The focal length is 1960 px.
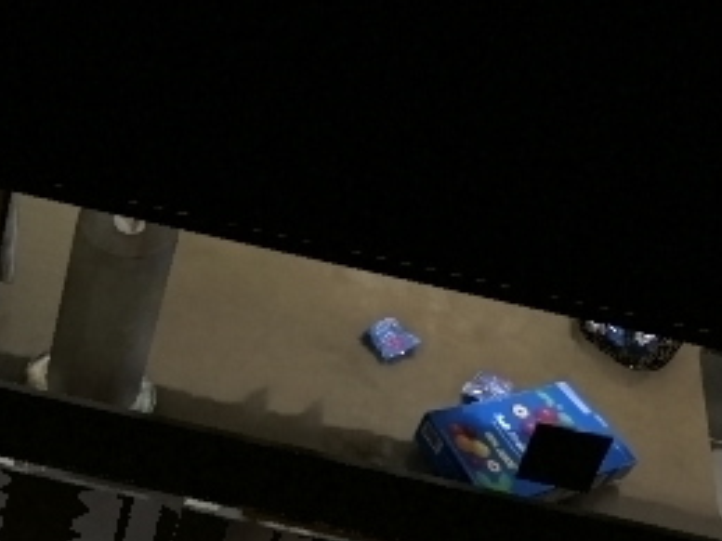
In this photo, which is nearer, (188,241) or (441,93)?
(441,93)

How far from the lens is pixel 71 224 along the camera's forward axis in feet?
9.56

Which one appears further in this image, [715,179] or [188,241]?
[188,241]

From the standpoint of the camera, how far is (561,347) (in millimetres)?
2977

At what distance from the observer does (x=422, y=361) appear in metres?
2.88

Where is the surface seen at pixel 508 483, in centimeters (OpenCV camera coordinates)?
(19.6, 28.5, 264.4)

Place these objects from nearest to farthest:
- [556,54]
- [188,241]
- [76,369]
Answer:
[556,54]
[76,369]
[188,241]

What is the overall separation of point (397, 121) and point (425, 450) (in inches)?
26.03

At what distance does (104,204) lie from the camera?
228.0 cm

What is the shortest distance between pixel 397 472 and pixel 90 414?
0.40 m

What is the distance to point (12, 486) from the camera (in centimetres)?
258.3

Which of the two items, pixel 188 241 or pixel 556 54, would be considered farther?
pixel 188 241

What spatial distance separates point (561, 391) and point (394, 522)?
1.202 feet

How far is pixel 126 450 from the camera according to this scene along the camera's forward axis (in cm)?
252.2

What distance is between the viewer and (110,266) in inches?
95.27

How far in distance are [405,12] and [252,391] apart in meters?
0.80

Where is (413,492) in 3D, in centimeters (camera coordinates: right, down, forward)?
(6.8, 28.6, 254.2)

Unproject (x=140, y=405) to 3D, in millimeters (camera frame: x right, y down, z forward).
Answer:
(-297, 183, 2632)

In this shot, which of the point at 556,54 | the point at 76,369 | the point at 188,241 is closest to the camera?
the point at 556,54

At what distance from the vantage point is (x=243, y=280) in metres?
2.91

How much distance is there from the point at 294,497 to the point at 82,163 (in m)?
0.57

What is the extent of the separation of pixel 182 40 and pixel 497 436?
0.84 metres

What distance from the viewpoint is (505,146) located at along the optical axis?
86.86 inches
